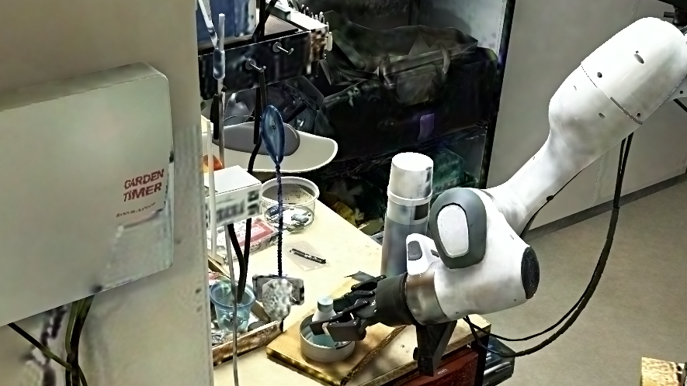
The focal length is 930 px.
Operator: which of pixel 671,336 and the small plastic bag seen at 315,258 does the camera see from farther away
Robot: pixel 671,336
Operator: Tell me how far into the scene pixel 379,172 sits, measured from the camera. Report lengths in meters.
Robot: 2.97 metres
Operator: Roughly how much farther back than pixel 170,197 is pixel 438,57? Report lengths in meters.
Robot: 2.01 metres
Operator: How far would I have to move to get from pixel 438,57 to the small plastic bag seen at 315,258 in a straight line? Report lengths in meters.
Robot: 1.20 metres
